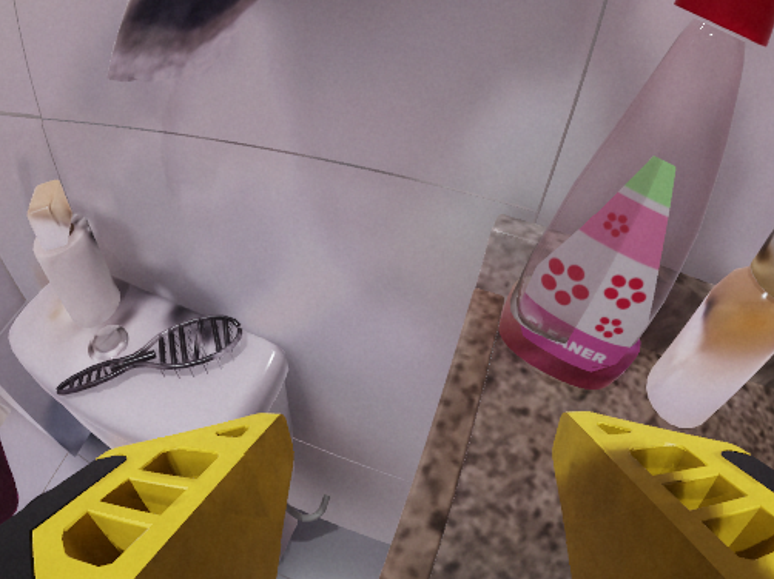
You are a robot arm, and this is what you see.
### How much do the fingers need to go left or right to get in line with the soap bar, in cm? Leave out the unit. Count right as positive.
-34.7

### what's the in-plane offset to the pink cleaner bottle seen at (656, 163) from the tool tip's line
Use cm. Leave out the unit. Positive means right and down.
+9.2, -4.2

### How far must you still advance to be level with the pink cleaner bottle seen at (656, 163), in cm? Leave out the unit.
9.4

